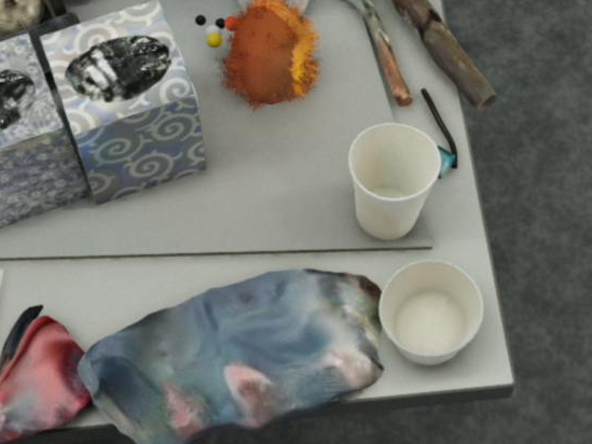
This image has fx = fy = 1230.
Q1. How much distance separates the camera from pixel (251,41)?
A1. The distance between the lens and pixel (251,41) is 1148 mm.

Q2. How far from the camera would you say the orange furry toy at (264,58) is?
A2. From where the picture was taken, the orange furry toy at (264,58) is about 1144 mm away.

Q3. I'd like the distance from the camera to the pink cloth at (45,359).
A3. The pink cloth at (45,359) sits 1068 mm from the camera.

